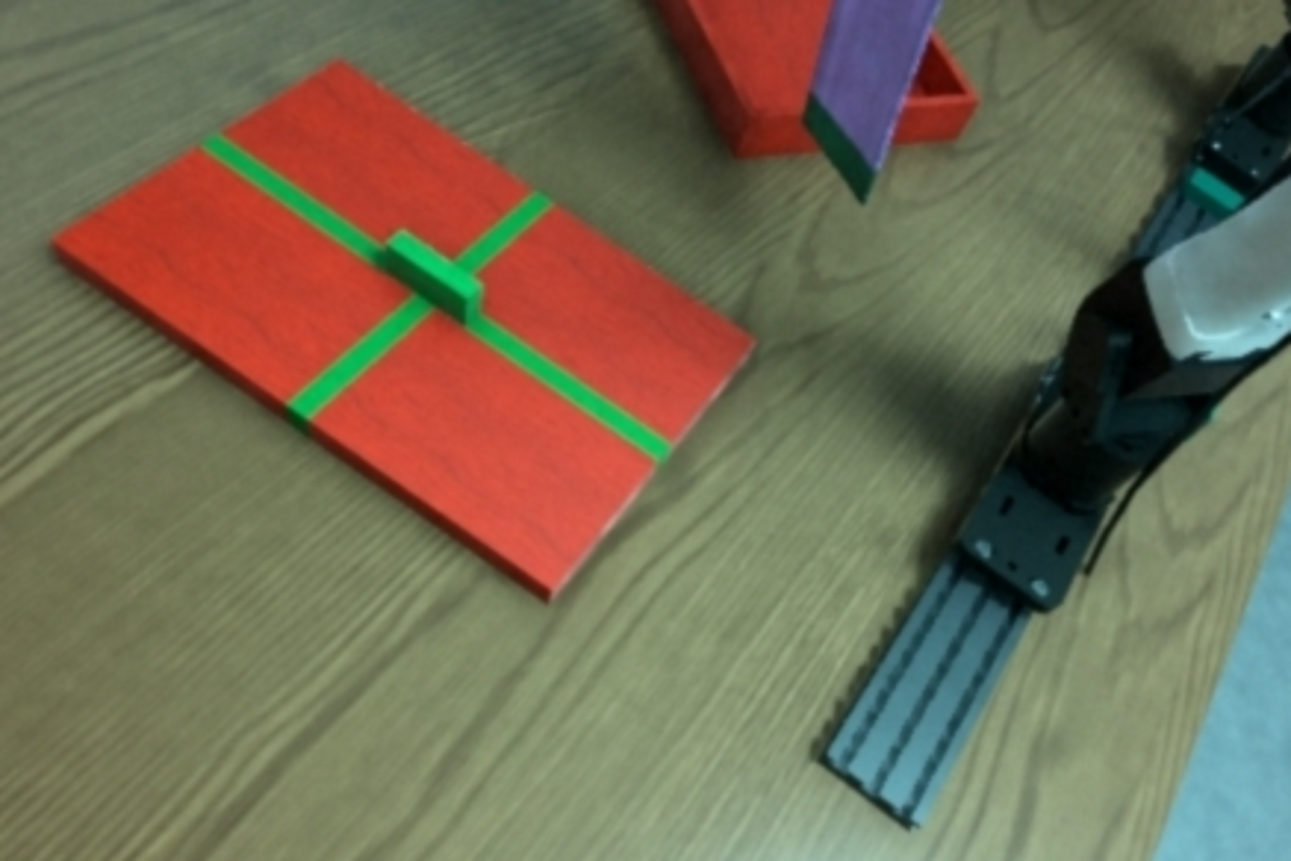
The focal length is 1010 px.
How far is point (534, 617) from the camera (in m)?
0.527
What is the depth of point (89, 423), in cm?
51.2
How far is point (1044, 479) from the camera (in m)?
0.606
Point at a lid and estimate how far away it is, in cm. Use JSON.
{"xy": [549, 378], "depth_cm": 57.5}
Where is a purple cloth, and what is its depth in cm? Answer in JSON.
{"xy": [862, 122], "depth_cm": 60.7}
